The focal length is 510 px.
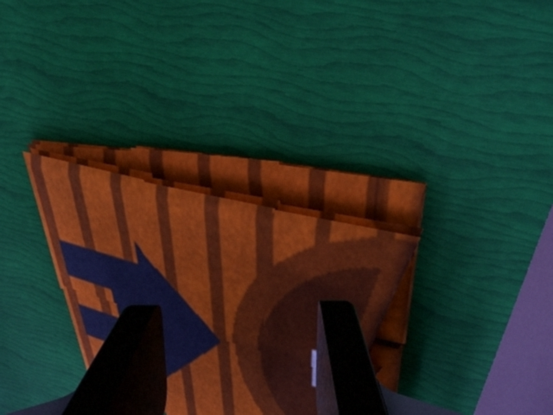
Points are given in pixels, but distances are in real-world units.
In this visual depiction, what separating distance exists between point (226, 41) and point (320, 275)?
109 mm

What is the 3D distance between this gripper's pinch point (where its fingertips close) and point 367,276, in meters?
0.13

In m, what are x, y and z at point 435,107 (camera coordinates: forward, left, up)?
(0.197, -0.061, 0.038)

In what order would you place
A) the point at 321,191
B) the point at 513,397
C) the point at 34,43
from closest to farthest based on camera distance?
the point at 321,191 < the point at 34,43 < the point at 513,397

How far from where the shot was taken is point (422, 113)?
0.656 ft

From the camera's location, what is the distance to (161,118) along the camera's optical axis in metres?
0.25

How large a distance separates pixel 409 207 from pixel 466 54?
0.206ft

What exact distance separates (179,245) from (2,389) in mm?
304

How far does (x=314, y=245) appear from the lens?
22.2cm

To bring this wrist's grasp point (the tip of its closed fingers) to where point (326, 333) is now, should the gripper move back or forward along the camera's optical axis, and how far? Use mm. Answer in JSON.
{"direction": "back", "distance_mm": 17}

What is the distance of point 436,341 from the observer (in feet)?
0.82

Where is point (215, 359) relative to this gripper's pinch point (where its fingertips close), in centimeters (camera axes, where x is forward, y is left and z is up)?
(18.7, 2.7, -5.8)

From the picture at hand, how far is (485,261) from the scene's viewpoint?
8.69 inches

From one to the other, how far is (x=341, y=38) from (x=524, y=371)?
0.26m

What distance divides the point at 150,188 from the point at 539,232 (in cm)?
17.0

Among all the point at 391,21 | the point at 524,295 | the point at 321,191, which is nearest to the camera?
the point at 391,21

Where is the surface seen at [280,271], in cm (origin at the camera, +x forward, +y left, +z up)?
(23.6, -0.2, -3.0)

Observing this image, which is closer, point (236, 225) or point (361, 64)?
point (361, 64)

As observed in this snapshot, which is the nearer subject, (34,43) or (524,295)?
(34,43)

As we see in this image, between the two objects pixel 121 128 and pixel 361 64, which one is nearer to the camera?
pixel 361 64

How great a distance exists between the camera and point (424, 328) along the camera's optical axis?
0.819ft

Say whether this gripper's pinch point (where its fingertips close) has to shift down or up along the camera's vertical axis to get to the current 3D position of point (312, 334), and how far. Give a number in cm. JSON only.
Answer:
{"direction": "down", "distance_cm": 3.5}

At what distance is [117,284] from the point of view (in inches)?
11.32

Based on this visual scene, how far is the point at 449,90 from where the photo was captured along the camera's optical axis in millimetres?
192

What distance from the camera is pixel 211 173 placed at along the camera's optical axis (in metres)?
0.24

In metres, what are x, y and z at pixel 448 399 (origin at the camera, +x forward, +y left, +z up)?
(0.266, -0.090, -0.100)

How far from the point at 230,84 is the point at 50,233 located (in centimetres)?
14.4
